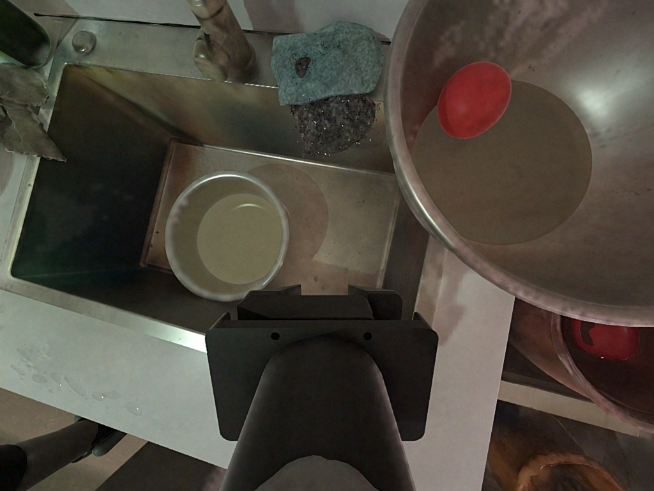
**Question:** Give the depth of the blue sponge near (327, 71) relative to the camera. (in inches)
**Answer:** roughly 9.3 inches

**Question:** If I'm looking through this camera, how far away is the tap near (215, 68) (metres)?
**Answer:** roughly 0.244 metres

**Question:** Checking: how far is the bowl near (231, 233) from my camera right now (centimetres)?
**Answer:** roughly 44.6 centimetres

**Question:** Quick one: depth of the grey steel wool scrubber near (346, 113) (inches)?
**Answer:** roughly 10.1 inches

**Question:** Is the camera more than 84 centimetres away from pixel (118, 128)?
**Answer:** no

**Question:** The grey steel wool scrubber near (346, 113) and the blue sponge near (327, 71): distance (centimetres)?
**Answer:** roughly 4.7 centimetres

